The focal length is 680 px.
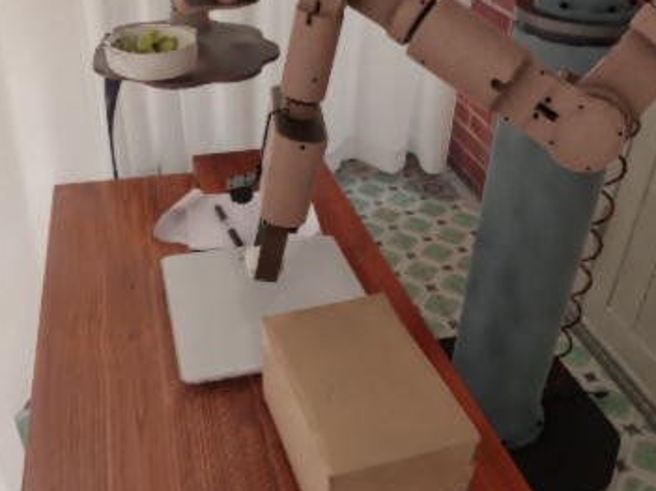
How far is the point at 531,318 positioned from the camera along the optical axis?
1.167m

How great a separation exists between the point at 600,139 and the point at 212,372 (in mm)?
479

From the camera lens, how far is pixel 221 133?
6.414ft

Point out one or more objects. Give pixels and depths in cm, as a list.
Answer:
- brown cardboard box [356, 396]: 64.3 cm
- white bowl [137, 70]: 119.3 cm

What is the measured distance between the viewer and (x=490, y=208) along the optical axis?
1.117 meters

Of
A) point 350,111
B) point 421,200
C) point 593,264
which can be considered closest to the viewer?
point 593,264

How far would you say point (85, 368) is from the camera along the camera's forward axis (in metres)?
0.817

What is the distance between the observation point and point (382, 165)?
209.8cm

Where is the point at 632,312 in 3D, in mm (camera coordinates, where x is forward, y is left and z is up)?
(1517, -655, -144)

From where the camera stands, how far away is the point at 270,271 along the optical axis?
76.5 centimetres

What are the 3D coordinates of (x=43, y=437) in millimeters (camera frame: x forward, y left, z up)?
(728, 307, -208)

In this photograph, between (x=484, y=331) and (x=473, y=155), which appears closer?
(x=484, y=331)

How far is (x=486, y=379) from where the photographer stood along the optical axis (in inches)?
49.69

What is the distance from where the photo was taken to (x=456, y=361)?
1318 mm

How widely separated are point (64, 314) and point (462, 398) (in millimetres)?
522

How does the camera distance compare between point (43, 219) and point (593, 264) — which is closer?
point (43, 219)

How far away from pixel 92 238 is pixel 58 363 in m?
0.280

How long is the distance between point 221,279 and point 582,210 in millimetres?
555
